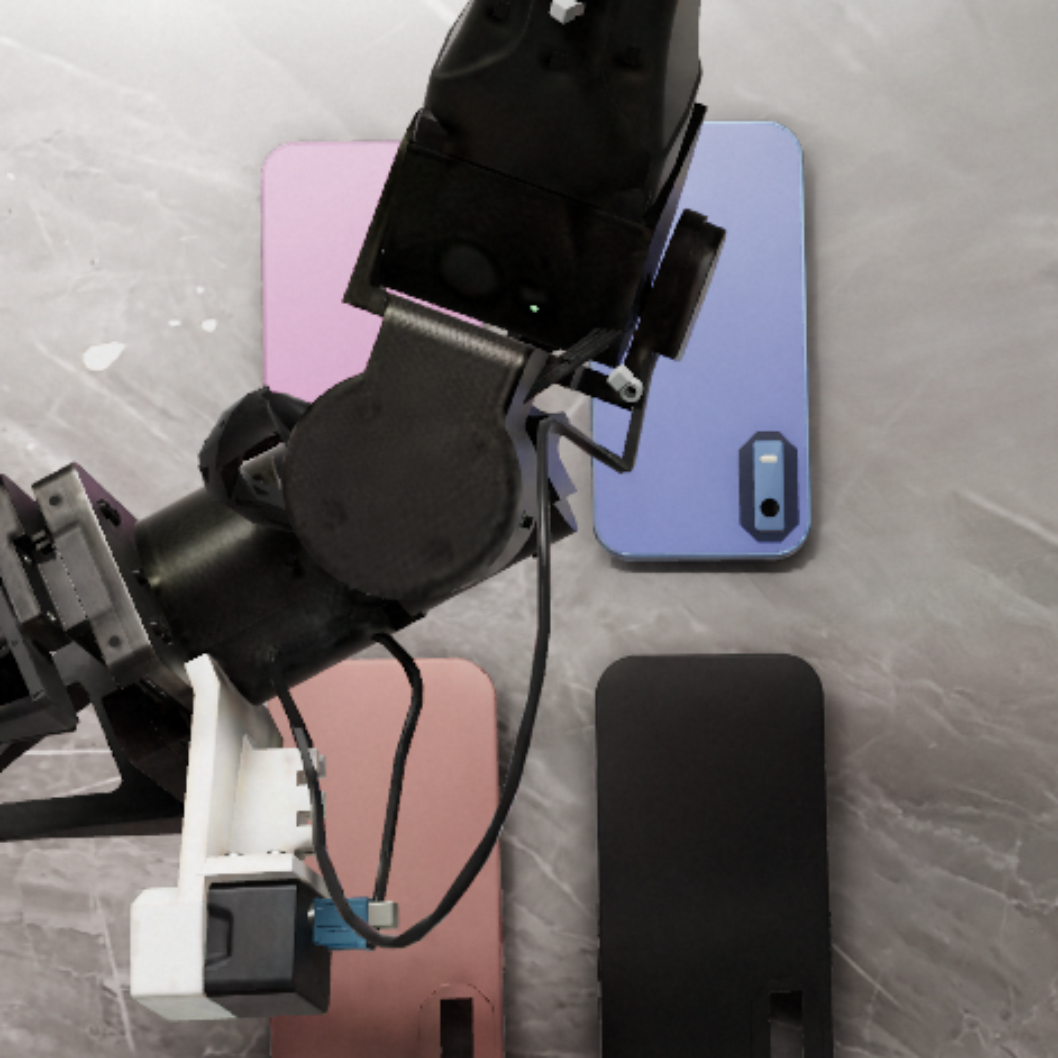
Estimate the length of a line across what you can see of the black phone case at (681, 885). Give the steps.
Real size ≈ 7.5 cm
Edges: (597, 887), (828, 882)
Size in pixels = √((828 − 597)² + (887 − 882)²) = 231 px
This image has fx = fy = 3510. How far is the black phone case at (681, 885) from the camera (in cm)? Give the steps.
Depth = focal length × real size ÷ size in pixels = 3510 × 7.5 ÷ 231 = 114.0 cm
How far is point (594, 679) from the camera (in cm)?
115.5
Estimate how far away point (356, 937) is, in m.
0.915
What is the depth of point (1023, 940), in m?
1.152
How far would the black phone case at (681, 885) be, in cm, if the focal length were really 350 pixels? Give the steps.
Depth = focal length × real size ÷ size in pixels = 350 × 7.5 ÷ 231 = 11.4 cm
